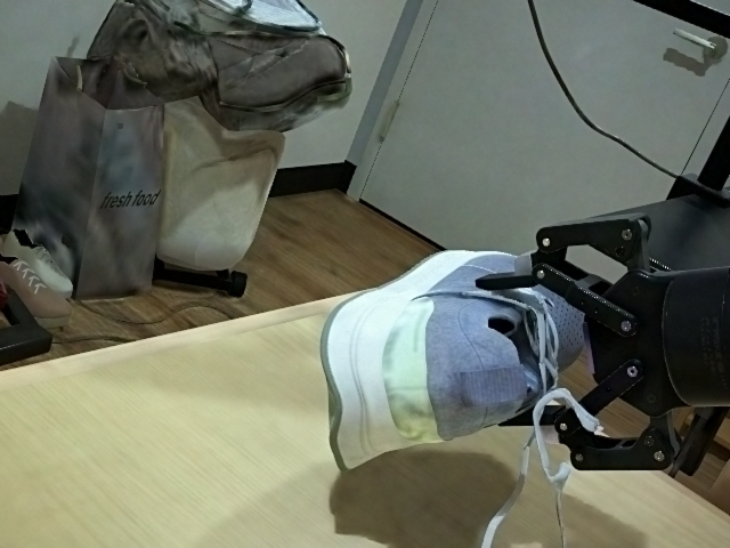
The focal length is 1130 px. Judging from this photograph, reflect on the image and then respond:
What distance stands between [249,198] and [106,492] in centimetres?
193.1

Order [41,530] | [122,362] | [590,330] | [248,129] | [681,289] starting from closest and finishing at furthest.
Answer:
[41,530]
[681,289]
[590,330]
[122,362]
[248,129]

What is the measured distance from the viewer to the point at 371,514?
676 mm

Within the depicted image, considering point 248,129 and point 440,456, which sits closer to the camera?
point 440,456

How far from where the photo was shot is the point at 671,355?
0.586 metres

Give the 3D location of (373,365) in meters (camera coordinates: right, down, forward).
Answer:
(0.005, 0.049, 0.604)

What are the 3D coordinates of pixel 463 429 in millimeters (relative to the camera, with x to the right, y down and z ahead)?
(53, 84, 607)

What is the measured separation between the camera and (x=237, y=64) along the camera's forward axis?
2.333 m

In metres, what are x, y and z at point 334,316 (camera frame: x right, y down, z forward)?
(-0.017, 0.024, 0.628)

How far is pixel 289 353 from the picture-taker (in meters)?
0.824

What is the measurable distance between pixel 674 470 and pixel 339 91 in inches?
63.85

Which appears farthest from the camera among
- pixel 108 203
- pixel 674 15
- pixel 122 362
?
pixel 108 203

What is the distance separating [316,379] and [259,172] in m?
1.747

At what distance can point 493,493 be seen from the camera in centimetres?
75.0

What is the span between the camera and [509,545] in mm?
701

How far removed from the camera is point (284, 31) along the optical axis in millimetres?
2448

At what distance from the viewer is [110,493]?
60.3 centimetres

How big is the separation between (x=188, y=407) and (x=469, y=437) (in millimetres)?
213

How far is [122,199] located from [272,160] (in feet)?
1.194

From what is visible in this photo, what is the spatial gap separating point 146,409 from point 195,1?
188.3 cm

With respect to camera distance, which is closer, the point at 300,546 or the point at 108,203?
the point at 300,546

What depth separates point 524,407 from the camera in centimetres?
68.2

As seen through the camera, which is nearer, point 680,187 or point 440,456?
point 440,456
